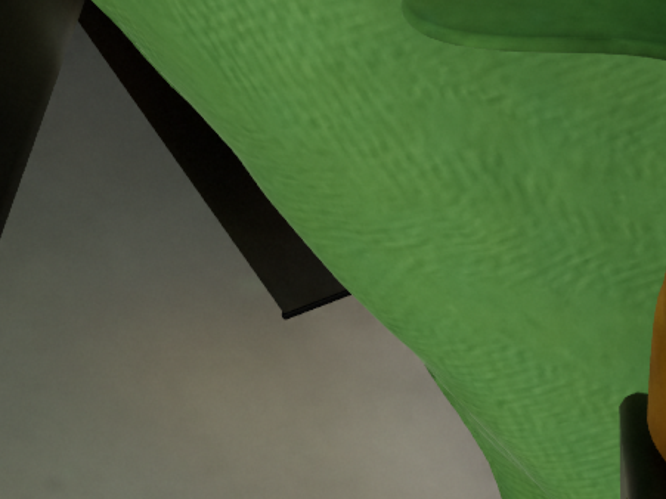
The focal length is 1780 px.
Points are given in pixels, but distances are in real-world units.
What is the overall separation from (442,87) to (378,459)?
2.817 feet

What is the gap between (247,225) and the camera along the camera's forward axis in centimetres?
92.7

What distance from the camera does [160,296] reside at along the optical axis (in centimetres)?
103.1

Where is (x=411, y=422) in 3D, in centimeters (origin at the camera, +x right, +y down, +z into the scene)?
(4.7, 10.4, 107.8)

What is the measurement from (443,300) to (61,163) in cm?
72.0

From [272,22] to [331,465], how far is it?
86.9 centimetres

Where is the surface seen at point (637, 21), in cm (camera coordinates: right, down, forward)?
(2.1, -1.6, 12.2)

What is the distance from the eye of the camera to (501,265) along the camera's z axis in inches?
10.71

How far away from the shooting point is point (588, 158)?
0.852 ft

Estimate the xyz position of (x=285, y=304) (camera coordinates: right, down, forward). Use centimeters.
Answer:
(-2.5, 3.0, 95.8)

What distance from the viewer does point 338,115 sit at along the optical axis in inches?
10.21

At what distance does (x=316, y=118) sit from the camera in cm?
26.1

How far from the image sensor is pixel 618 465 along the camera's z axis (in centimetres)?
29.7

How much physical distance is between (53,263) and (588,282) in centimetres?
77.2

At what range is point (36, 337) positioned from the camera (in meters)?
1.056

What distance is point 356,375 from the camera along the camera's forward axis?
1058mm
